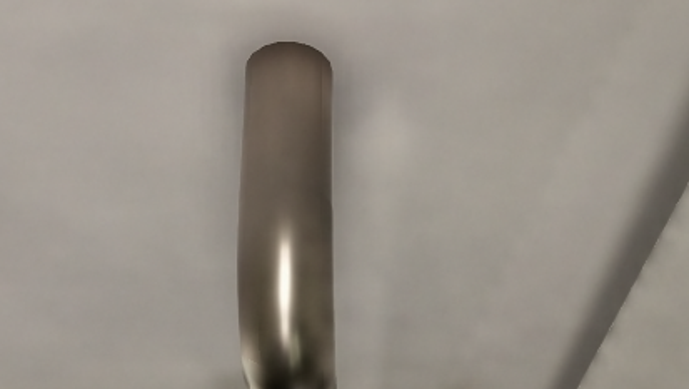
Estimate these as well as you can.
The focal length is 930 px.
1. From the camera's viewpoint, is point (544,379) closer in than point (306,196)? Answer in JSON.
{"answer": false}
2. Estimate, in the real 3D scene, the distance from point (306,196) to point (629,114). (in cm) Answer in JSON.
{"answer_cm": 3.5}
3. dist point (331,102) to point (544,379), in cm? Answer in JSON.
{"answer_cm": 7.8}
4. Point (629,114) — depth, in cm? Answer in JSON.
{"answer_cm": 9.0}
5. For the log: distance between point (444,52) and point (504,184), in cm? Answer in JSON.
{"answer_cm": 2.1}
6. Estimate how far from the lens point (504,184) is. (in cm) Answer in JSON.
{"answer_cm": 9.9}
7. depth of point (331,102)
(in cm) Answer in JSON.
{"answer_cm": 8.1}
